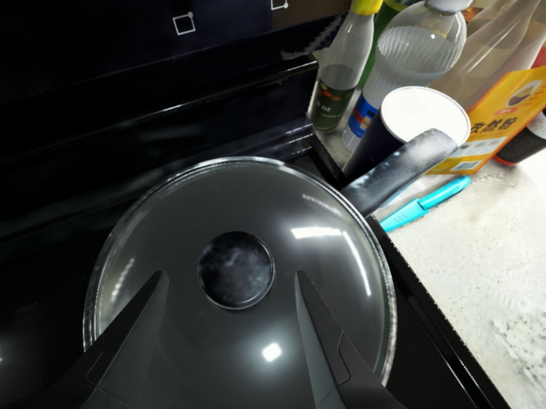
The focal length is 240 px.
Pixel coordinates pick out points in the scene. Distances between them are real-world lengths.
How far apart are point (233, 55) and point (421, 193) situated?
32.7cm

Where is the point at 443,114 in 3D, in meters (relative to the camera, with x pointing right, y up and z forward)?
(0.169, 0.091, 0.257)

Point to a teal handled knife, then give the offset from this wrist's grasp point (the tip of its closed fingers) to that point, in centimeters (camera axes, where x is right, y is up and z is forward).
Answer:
(408, 211), offset (20.7, 2.7, 22.8)

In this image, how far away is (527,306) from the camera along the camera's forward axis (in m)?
0.32

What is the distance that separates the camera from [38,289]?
9.12 inches

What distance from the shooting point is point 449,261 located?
1.095 feet

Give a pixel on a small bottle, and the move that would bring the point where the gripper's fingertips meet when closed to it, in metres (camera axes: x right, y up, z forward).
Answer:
(355,39), offset (0.114, 0.226, 0.161)

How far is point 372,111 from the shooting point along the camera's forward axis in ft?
1.06

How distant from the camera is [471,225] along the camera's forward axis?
1.179ft

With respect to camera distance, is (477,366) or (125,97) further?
(477,366)

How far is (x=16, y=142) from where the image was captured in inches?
7.66

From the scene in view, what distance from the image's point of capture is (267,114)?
0.29 m

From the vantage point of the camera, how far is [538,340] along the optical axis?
30.2 centimetres

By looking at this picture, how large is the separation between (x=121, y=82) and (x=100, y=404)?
192 millimetres

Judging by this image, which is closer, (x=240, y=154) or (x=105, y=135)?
(x=105, y=135)

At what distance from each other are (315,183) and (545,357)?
0.34 metres

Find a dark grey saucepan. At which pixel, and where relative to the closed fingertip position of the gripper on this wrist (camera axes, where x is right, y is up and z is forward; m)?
(426, 147), offset (0.142, 0.082, 0.079)

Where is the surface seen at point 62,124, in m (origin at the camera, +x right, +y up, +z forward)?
(-0.173, 0.065, 0.180)

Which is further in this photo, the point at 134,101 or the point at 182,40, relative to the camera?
the point at 134,101

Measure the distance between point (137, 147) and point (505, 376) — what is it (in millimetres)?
469
